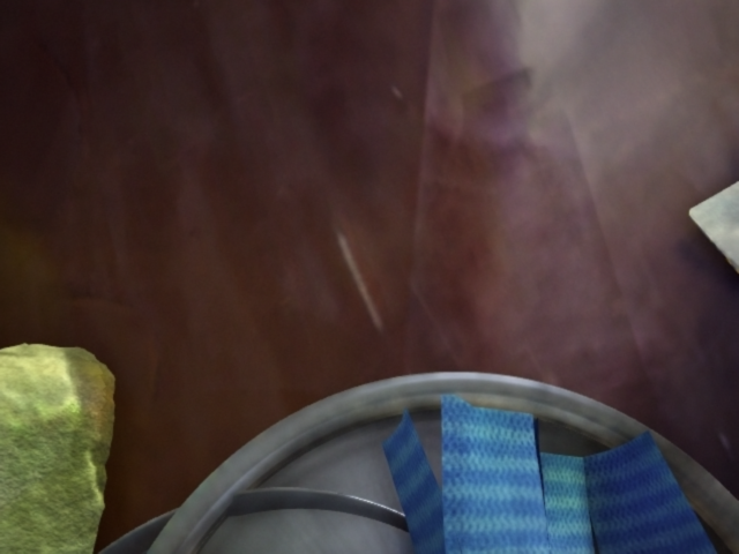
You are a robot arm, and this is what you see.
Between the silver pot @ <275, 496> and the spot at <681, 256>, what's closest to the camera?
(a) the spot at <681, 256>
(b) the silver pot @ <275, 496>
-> b
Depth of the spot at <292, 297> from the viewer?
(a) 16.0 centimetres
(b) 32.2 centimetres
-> b
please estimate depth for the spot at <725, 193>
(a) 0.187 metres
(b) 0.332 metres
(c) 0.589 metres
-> b
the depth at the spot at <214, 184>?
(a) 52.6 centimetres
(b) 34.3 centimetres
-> b
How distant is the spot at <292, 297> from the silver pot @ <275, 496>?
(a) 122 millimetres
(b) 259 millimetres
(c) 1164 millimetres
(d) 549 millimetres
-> a
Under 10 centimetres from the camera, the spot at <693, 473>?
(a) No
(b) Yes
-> a
